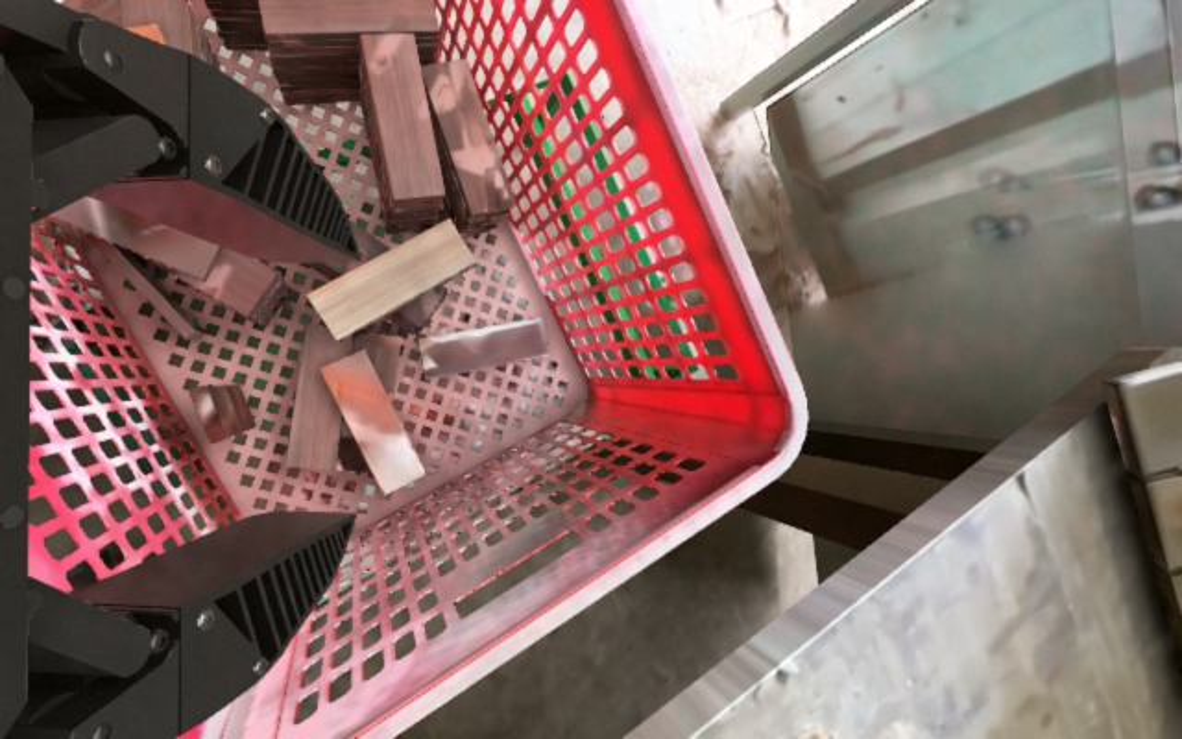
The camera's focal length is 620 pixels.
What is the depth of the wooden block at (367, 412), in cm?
64.2
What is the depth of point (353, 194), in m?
0.679
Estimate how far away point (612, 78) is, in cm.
41.0
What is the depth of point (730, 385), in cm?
46.3
